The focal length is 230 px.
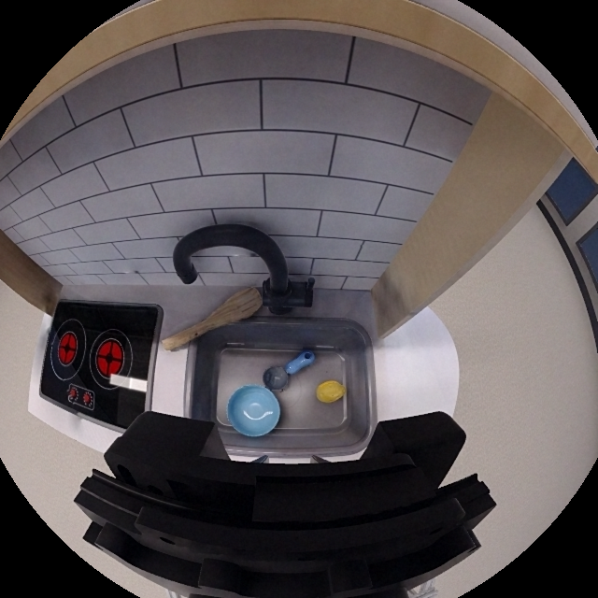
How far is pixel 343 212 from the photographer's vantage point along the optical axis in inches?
7.62

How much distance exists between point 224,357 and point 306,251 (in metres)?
0.202

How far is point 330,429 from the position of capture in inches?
11.66

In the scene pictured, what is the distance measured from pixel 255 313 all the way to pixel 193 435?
0.883ft

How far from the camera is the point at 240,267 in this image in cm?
27.5

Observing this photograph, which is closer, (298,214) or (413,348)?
(298,214)

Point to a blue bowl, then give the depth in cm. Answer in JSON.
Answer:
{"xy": [258, 415], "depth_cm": 29.8}

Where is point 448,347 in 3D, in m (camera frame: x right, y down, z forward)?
(0.226, 0.073, 0.299)

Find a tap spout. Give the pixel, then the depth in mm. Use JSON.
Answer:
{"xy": [269, 247], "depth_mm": 198}

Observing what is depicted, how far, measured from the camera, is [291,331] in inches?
12.02

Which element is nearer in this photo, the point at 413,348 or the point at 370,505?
the point at 370,505

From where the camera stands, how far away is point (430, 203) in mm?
174

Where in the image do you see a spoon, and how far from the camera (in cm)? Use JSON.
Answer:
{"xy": [277, 375], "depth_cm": 32.4}

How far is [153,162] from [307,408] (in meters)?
0.339

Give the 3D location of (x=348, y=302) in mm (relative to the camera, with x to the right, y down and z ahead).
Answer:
(68, 5, 320)

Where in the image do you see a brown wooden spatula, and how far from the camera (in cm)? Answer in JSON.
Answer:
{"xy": [235, 306], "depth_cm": 29.8}

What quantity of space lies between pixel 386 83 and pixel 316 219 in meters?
0.131

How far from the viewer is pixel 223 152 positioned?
0.447 ft

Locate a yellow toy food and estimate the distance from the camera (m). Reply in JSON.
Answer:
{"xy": [336, 390], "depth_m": 0.296}

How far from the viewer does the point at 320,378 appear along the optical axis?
0.328m

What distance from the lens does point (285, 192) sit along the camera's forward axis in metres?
0.173

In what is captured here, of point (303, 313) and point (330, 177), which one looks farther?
point (303, 313)
